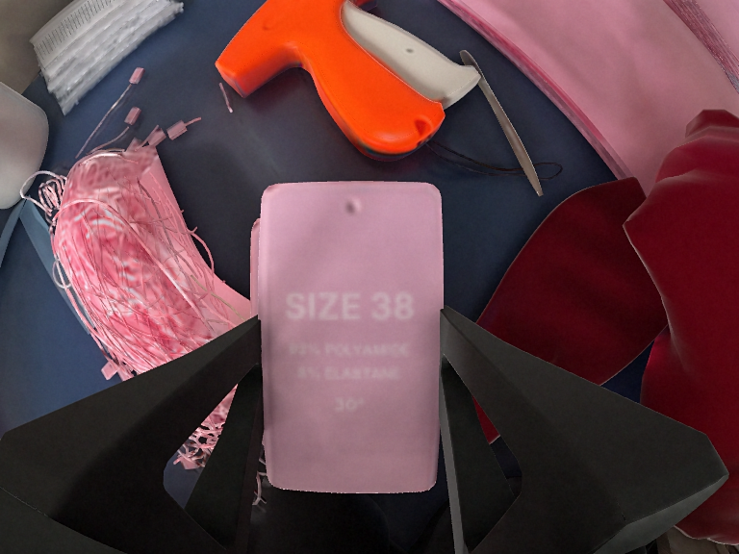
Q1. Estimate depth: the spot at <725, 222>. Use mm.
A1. 77 millimeters.

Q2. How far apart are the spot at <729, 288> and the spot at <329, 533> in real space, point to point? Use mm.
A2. 179 millimeters.

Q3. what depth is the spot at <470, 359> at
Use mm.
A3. 64 millimeters.

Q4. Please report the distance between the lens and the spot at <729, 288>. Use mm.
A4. 75 millimeters.

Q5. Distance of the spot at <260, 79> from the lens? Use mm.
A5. 151 millimeters.

